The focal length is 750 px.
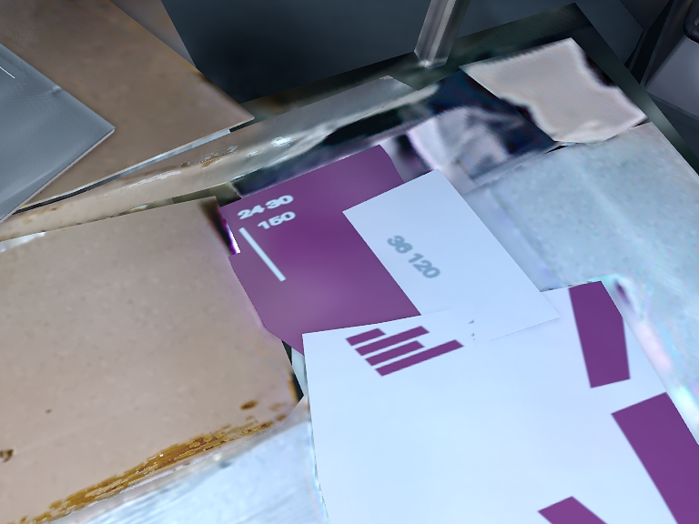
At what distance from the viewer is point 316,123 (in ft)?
3.34

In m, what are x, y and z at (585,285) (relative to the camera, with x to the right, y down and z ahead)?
(0.305, 0.030, 0.964)

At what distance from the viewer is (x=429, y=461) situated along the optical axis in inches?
32.52

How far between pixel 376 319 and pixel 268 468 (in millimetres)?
215

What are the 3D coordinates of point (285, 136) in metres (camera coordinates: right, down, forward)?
(-0.086, -0.168, 0.997)

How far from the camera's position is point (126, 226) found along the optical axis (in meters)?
0.89

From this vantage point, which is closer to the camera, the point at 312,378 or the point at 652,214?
the point at 312,378

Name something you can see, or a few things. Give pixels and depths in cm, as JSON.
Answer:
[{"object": "beige sheet", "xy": [564, 75], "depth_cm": 111.6}]

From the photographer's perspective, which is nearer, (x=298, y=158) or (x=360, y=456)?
(x=360, y=456)

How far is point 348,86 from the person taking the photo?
3.513 feet

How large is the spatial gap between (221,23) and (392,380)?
4.766 ft

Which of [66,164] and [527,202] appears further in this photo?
[527,202]

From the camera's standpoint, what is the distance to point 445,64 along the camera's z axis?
1.12m

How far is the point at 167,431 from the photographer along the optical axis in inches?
31.23

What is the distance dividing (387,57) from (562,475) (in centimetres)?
145.7

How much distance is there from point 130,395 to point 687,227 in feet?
2.53

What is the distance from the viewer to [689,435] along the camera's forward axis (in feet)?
2.94

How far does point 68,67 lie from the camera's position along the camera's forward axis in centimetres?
96.2
